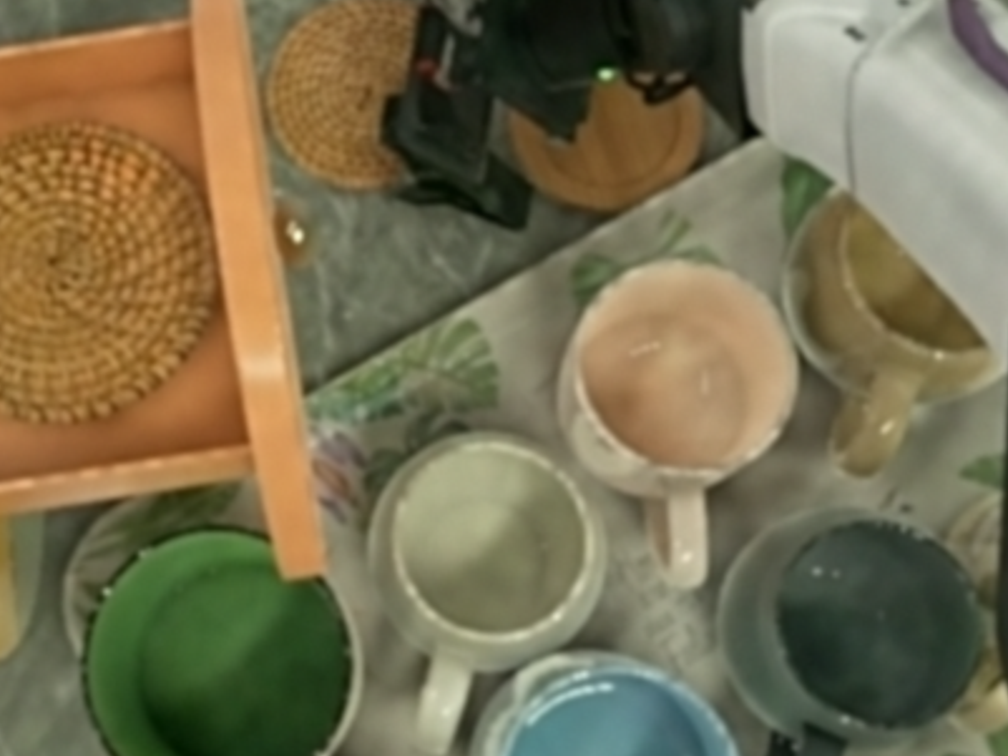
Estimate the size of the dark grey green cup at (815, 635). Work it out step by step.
Real size ≈ 9.3 cm
Endpoints: (745, 547), (902, 745)
Apparent size = √((902 - 745)² + (745 - 547)²) = 253 px
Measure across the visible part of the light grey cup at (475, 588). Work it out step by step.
Real size ≈ 9.0 cm
Endpoints: (385, 489), (540, 659)
Apparent size = √((540 - 385)² + (659 - 489)²) = 230 px
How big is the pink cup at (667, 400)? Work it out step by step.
Real size ≈ 10.3 cm
Endpoints: (622, 489), (734, 271)
Apparent size = √((734 - 622)² + (489 - 271)²) = 245 px
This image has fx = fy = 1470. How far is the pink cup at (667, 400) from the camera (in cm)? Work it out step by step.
Depth = focal length × real size / apparent size = 1470 × 10.3 / 245 = 61.8 cm
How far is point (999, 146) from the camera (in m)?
0.351
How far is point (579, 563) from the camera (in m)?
0.629
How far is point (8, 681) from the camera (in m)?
0.658
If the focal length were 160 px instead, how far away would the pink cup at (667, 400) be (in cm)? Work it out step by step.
Depth = focal length × real size / apparent size = 160 × 10.3 / 245 = 6.7 cm
